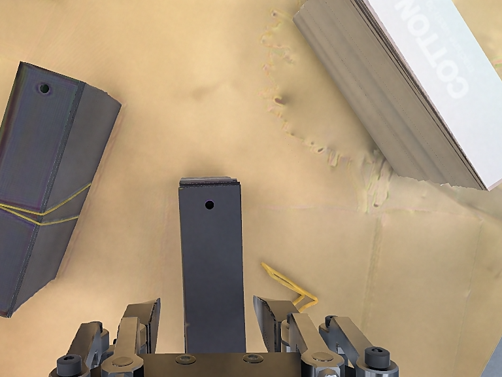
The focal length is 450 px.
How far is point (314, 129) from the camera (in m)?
0.30
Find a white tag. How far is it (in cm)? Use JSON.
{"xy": [382, 28], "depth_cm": 19.5}
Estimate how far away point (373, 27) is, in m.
0.20
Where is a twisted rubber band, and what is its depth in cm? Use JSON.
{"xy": [295, 288], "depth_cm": 30.7}
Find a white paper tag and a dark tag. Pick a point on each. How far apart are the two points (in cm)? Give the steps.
White paper tag: pixel (439, 27), depth ≈ 19.4 cm
Dark tag: pixel (204, 259), depth ≈ 23.0 cm
Offset across the image ≈ 14.6 cm
Depth offset = 23.0 - 19.4 = 3.6 cm
Distance = √(offset across the image² + depth offset²) = √(14.6² + 3.6²) = 15.0 cm
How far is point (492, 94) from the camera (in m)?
0.20
